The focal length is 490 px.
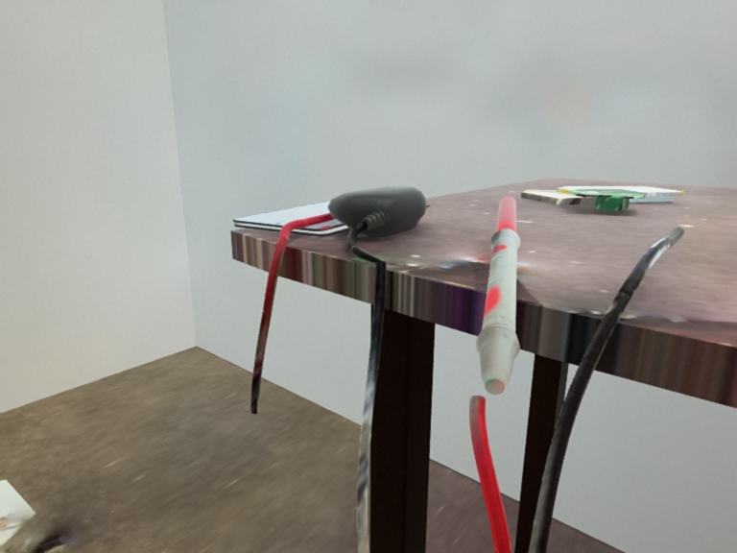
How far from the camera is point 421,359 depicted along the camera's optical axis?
40.4cm

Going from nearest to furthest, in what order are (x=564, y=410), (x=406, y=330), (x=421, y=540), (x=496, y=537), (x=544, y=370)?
(x=496, y=537)
(x=564, y=410)
(x=406, y=330)
(x=421, y=540)
(x=544, y=370)

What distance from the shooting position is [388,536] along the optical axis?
44.7cm

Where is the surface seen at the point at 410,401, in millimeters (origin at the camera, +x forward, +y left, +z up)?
(402, -34, -102)

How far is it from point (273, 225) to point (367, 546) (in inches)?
7.33

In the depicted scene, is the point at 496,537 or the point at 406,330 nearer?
the point at 496,537

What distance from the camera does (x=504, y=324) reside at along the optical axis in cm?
14.5

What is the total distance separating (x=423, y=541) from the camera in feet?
1.532

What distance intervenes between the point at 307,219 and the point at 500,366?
0.190 m

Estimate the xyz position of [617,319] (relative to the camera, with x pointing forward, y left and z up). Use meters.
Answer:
(0.152, -0.077, -0.013)

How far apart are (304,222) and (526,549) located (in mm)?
768

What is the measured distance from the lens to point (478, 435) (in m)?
0.124

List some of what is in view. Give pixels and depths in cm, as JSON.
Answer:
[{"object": "dark grey corded teardrop", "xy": [392, 204], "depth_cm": 27.9}, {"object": "test probe", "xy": [503, 345], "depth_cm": 13.7}, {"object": "red cord", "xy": [479, 435], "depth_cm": 12.4}, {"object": "black cord", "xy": [647, 259], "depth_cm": 16.6}]

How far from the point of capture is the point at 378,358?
22.3cm

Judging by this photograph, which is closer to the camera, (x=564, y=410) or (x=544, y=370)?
(x=564, y=410)

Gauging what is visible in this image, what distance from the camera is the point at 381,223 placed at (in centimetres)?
27.6

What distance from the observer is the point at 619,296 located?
0.510 feet

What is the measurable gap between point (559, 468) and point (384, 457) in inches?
12.30
